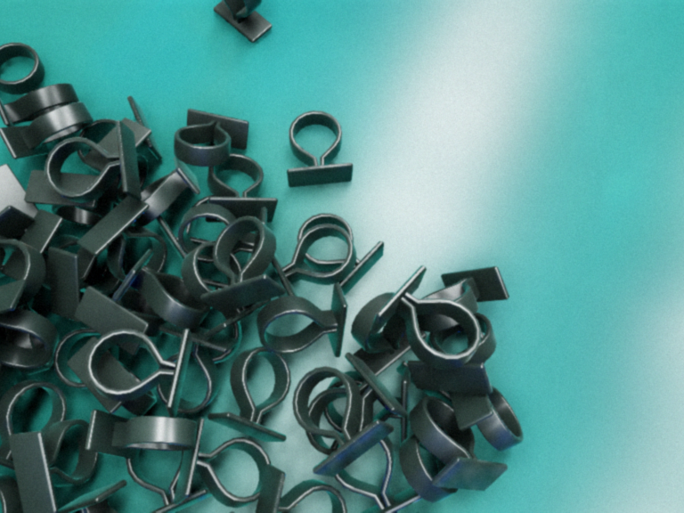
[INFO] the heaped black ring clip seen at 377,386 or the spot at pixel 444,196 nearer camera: The heaped black ring clip seen at 377,386
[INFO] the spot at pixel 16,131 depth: 13 centimeters
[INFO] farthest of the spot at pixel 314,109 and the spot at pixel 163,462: The spot at pixel 314,109
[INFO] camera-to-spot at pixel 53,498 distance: 11 centimeters
